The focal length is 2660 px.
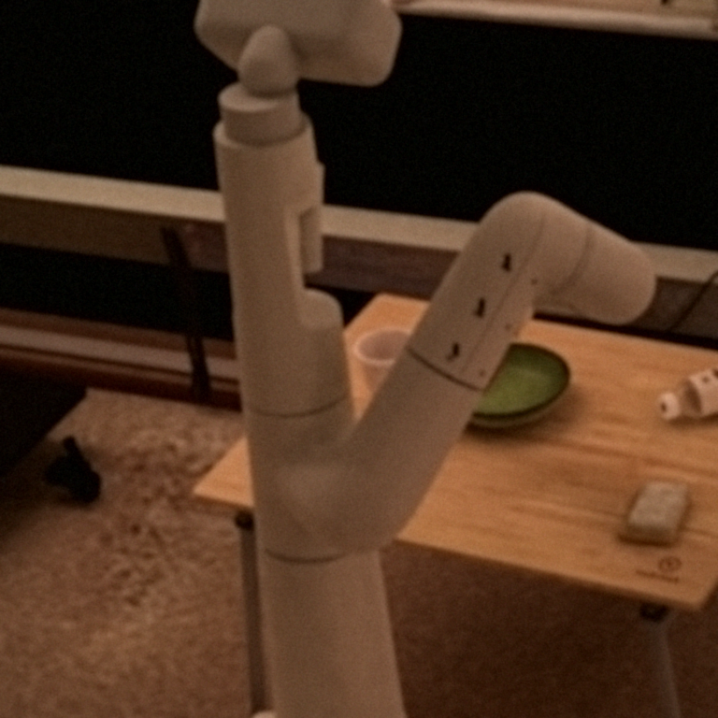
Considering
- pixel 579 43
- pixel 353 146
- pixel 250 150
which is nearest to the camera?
pixel 250 150

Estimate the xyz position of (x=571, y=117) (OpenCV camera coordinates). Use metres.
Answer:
(0.359, -0.408, 4.488)

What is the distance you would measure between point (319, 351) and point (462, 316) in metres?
0.202

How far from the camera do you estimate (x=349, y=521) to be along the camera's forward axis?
3232mm

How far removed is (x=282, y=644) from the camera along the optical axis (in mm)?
3493

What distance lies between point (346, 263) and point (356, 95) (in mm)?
294

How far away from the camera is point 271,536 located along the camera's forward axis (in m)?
3.412

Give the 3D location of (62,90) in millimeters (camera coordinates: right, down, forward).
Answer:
(-550, -498, 4928)

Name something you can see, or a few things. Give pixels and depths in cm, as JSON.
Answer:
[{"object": "white plastic bottle", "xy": [691, 398], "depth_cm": 394.4}, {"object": "small kitchen sponge", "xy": [653, 500], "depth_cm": 376.0}]

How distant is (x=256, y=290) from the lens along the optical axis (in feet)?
10.586

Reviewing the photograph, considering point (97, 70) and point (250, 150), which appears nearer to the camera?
point (250, 150)

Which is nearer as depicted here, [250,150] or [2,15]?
[250,150]

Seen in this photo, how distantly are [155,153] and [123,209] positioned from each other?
14.3 centimetres

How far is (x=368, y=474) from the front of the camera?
3.215 meters

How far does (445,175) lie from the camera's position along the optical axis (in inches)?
183.51

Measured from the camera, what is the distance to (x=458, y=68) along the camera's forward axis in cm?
453.3

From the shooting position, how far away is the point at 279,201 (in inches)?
124.67

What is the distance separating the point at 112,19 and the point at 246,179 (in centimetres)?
171.2
